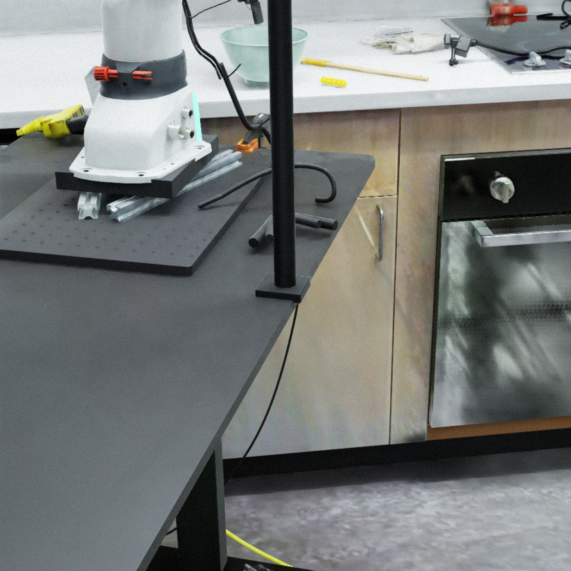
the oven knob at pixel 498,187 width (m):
0.05
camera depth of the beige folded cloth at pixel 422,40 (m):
2.25
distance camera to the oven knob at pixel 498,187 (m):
2.08
